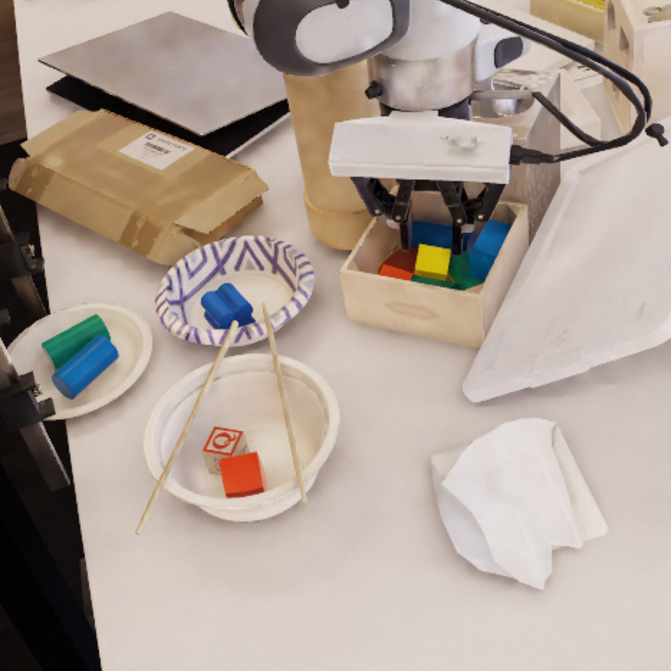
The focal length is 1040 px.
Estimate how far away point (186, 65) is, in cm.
131.8
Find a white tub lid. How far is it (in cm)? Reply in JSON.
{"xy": [614, 282], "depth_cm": 81.9}
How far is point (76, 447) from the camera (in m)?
0.907
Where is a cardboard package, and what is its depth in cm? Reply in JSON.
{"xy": [168, 186], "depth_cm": 110.2}
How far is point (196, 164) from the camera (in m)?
1.127
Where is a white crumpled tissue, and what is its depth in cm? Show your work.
Position in the image: (476, 484)
Edges: (481, 436), (549, 574)
Span in the image = sqrt((549 - 481)^2 + (574 - 436)^2) = 154 px
Actual span: about 10.9 cm
Distance from the camera = focal length * actual span / span in the image = 1040 * 10.9 / 154 = 73.6 cm
